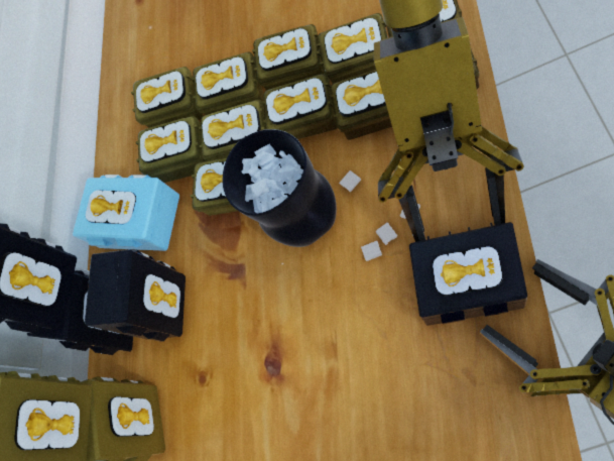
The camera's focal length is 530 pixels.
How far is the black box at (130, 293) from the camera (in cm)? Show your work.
Physical size ~ 12.5 cm
Edge pixels: (87, 289), (184, 299)
Size in pixels = sqrt((184 - 87)**2 + (299 - 289)**2) = 98 px
Depth = focal length * physical size / size in pixels = 530 * 12.5 / 98 = 67.6 cm
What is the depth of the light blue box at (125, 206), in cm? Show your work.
Physical size ~ 9.9 cm
Edge pixels: (124, 249), (127, 177)
Size in pixels = sqrt((127 - 124)**2 + (249 - 177)**2) = 72 px
Depth = focal length * physical size / size in pixels = 530 * 9.9 / 72 = 72.9 cm
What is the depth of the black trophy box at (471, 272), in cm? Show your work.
Physical size ~ 11.9 cm
Edge pixels: (414, 283), (521, 264)
Size in pixels = sqrt((521 - 414)**2 + (283 - 264)**2) = 109 px
Depth = focal length * physical size / size in pixels = 530 * 11.9 / 109 = 57.9 cm
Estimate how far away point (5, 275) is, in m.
0.54
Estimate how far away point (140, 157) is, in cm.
75.1
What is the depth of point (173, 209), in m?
0.76
